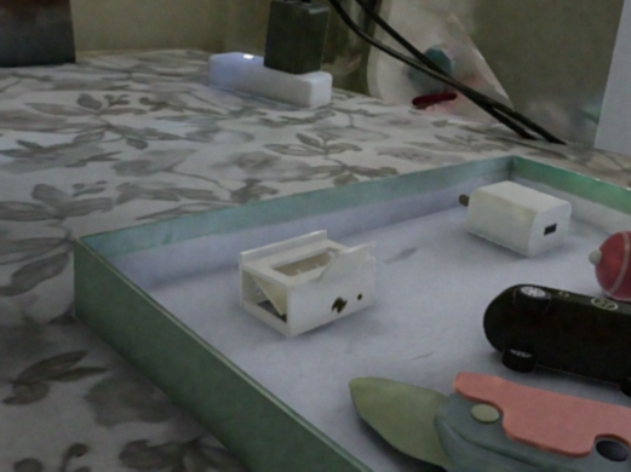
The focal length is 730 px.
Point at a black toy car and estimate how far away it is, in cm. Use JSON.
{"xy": [580, 338], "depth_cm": 27.4}
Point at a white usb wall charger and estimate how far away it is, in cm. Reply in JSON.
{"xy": [538, 222], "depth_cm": 38.4}
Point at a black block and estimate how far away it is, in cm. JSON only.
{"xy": [303, 44], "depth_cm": 67.0}
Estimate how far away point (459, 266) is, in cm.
36.8
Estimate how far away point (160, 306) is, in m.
0.239
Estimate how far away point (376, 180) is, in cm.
39.9
